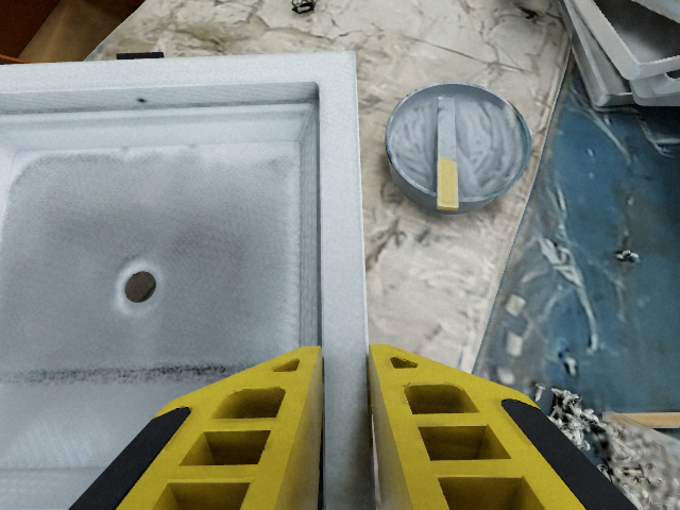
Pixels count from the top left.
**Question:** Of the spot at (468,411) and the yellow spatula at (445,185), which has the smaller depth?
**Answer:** The spot at (468,411)

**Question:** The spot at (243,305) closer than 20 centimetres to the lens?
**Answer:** Yes

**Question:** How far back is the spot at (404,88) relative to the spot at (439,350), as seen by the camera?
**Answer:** 4.5 centimetres

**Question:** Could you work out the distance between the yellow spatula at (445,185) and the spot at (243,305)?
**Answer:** 8.9 centimetres

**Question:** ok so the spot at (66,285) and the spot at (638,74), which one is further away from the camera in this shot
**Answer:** The spot at (638,74)

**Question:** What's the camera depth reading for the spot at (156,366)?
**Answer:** 11.5 centimetres

